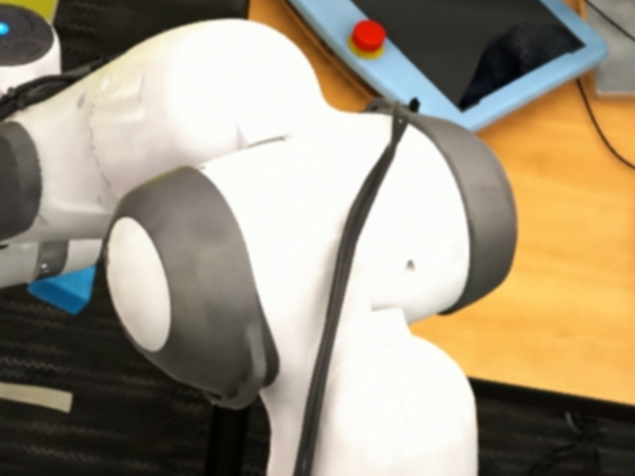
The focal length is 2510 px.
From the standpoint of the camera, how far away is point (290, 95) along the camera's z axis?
131.4 cm

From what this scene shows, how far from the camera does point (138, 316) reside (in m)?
1.236

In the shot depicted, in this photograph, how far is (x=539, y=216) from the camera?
222.2 centimetres

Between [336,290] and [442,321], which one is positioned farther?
[442,321]

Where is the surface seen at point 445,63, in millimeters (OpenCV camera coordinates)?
(114, -155, 2234)

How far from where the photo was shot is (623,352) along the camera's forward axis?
2.158m

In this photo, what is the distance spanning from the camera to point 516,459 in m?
2.933

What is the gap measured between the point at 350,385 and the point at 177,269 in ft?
0.337

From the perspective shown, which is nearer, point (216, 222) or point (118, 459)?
point (216, 222)

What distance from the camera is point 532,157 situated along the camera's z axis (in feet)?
7.415

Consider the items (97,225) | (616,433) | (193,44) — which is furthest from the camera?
(616,433)

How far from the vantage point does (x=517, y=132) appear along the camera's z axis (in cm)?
227.3

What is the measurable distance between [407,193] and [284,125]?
0.274 feet

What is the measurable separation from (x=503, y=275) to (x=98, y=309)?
164.8 cm

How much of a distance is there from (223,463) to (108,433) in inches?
8.09

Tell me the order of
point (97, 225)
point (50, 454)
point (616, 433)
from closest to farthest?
1. point (97, 225)
2. point (50, 454)
3. point (616, 433)

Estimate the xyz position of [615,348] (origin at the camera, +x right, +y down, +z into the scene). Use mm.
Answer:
(256, 95, 2159)

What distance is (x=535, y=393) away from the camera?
2120 millimetres

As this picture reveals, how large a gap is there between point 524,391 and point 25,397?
0.437 m

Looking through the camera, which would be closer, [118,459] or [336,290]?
[336,290]

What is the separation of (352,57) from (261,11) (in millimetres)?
115

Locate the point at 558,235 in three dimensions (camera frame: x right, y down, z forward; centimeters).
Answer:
(21.2, -0.2, 221.5)

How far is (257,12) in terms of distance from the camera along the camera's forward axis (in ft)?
7.483
